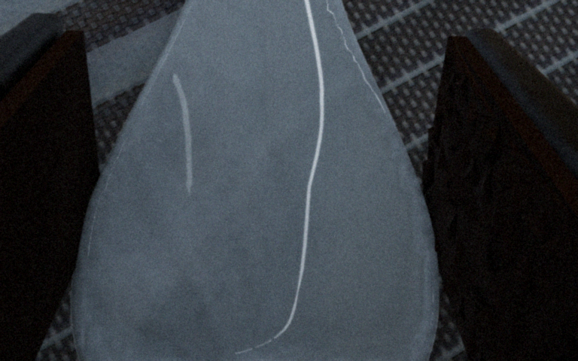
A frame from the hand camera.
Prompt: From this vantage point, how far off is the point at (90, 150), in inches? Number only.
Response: 3.3

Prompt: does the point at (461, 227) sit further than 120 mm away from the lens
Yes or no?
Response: No.

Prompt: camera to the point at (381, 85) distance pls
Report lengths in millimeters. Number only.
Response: 139

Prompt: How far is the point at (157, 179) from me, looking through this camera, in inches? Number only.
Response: 3.5

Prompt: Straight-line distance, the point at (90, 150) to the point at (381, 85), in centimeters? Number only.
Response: 7.2

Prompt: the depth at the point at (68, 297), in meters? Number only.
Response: 0.126

